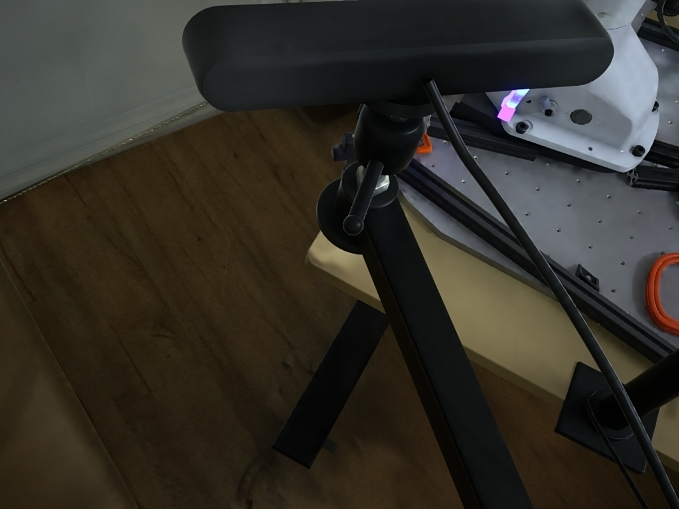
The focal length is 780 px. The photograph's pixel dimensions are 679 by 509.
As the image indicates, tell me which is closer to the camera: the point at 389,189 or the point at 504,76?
the point at 504,76

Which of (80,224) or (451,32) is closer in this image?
(451,32)

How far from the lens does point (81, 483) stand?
93.6cm

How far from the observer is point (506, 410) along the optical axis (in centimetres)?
160.0

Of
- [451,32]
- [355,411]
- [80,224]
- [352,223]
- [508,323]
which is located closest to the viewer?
[451,32]

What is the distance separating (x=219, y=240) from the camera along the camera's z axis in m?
1.682

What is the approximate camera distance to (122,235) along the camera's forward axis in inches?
64.90

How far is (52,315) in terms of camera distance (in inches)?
60.36

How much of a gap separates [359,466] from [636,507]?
22.38 inches

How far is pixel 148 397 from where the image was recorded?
1485mm

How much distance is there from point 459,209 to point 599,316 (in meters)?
0.187

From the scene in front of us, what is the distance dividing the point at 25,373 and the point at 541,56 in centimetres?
86.3

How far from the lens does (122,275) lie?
1602 millimetres

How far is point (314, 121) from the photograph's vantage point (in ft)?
6.122

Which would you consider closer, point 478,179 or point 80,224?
point 478,179

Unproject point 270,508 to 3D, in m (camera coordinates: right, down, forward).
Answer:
(-0.125, 0.464, 1.421)

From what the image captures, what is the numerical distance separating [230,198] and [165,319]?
1.069ft

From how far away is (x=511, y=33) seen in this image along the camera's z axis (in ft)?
0.990

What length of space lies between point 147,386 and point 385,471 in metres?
0.486

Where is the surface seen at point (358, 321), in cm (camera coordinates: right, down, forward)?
(3.7, 12.9, 149.5)

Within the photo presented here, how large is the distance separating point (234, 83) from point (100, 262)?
140.8 centimetres

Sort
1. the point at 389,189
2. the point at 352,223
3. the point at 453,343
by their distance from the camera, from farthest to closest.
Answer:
the point at 389,189, the point at 453,343, the point at 352,223

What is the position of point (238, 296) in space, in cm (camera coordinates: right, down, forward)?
(-21.1, 8.8, 162.3)
